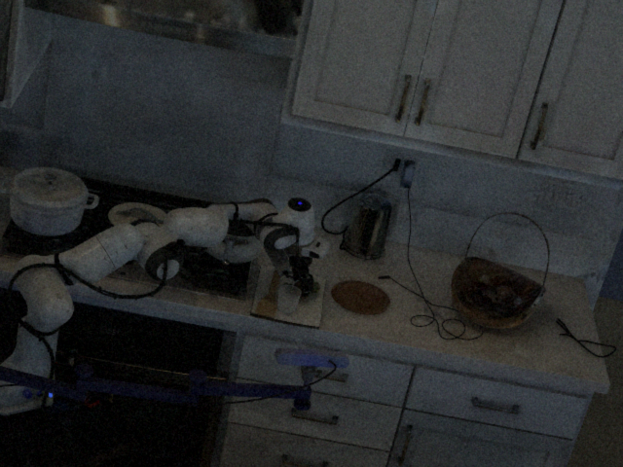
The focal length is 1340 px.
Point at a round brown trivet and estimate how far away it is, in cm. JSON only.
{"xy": [357, 292], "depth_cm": 428.8}
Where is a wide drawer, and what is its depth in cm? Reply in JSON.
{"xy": [522, 407], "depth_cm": 419.0}
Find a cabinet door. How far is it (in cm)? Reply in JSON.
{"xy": [377, 80], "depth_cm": 402.7}
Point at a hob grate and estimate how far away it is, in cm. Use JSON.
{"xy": [11, 228], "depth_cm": 413.7}
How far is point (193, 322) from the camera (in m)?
4.118
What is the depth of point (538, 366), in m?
4.128
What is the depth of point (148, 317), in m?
4.103
